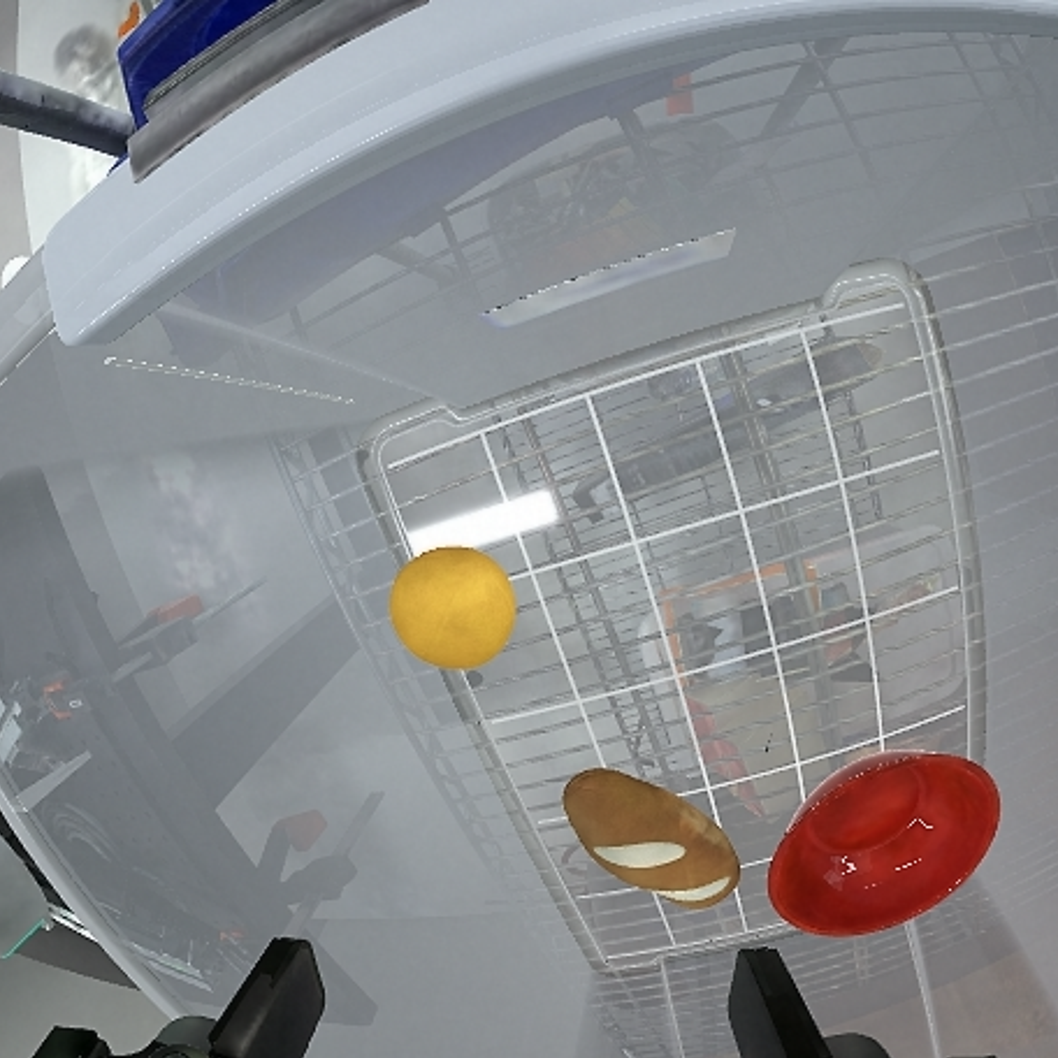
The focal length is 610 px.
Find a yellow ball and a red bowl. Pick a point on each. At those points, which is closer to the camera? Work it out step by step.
Yellow ball: at (448, 583), depth ≈ 27.8 cm
Red bowl: at (903, 836), depth ≈ 35.2 cm
Depths: 27.8 < 35.2
Closer to the camera: yellow ball
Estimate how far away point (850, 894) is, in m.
0.347
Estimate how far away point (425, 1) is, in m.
0.046
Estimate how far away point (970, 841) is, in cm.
30.7
